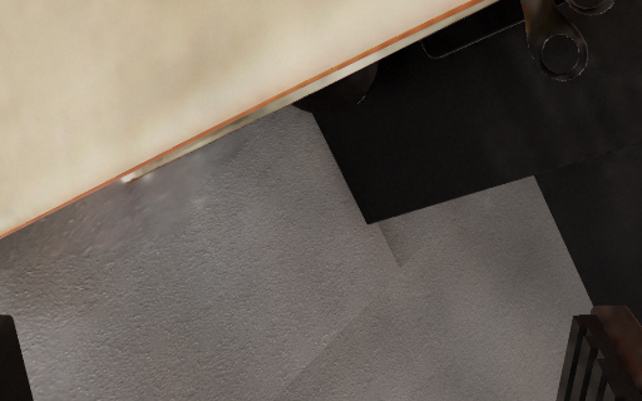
The remaining forward travel before the fingers are even with the long ring spanner near (x=538, y=30) is 0.361 metres.
Taken left-right from the claw, the point at (x=536, y=43) is located 0.139 metres to the right.
The straight-line distance between the gripper tips and the point at (x=531, y=18) is 0.393 metres.
To be level with the point at (x=536, y=43), the gripper must still advance 0.360 metres.
